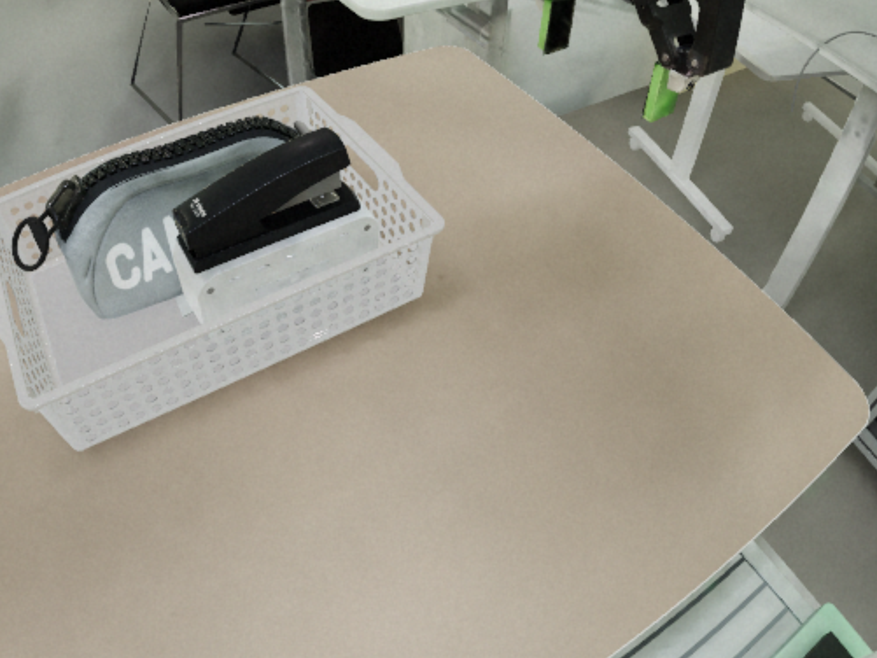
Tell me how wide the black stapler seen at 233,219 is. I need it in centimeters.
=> approximately 5.6 cm
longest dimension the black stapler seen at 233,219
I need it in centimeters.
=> approximately 11.5 cm
